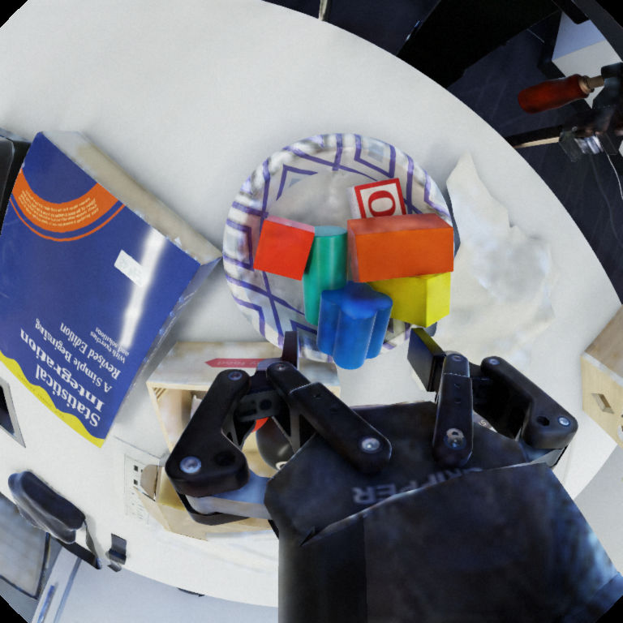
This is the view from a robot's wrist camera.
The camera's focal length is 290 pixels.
(1) Let me know whether the orange-red block near (x=425, y=255) is farther from the camera than 0.3 meters. Reply YES or NO.
Solution: NO.
(2) depth check: the blue book near (x=67, y=247) vs the black bag near (x=47, y=503), which is farther
Solution: The black bag.
(3) How far is the red cube near (x=283, y=256) away from the blue book near (x=67, y=247), in m?
Solution: Approximately 0.157 meters.
